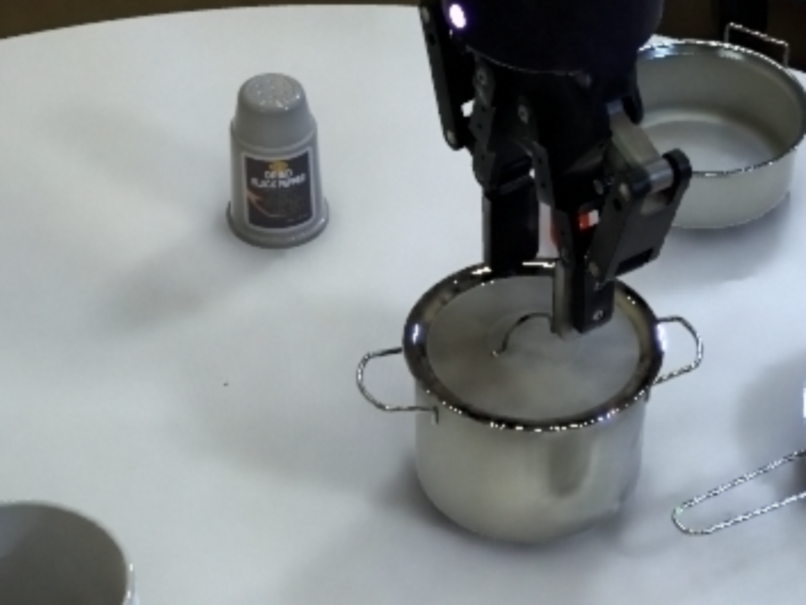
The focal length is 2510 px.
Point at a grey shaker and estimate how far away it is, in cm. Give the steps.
Position in the image: (270, 190)
Edges: (277, 73), (277, 248)
Apparent size = 248 - 73 = 175 px
Real size ≈ 7.7 cm
Distance = focal length * real size / apparent size = 2510 * 7.7 / 175 = 110.4 cm
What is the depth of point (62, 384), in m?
1.02
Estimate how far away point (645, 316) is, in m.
0.97
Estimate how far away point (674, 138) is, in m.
1.17
